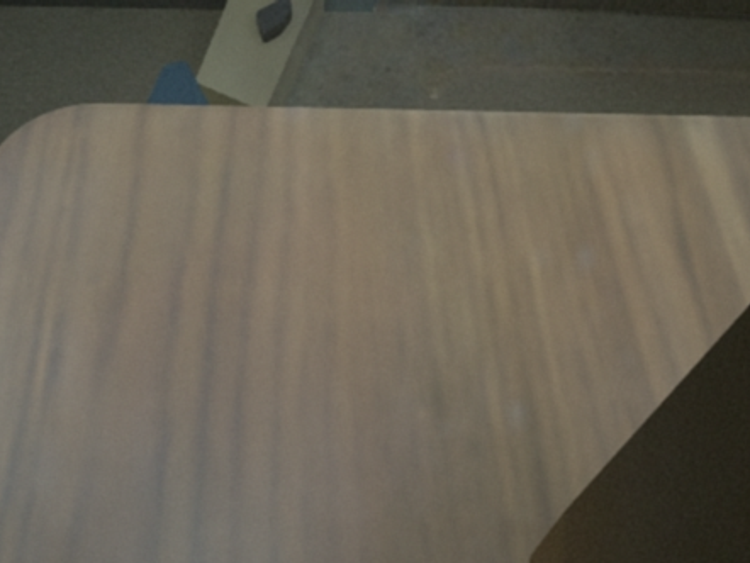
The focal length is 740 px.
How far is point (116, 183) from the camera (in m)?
0.212
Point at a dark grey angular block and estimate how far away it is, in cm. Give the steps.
Position in the image: (272, 21)
Edges: (256, 21), (290, 21)
Apparent size = 290 − 256 = 34 px
Real size ≈ 6.2 cm
Depth = focal length × real size / apparent size = 740 × 6.2 / 34 = 134.9 cm
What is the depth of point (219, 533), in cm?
16.7
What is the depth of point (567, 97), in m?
1.473
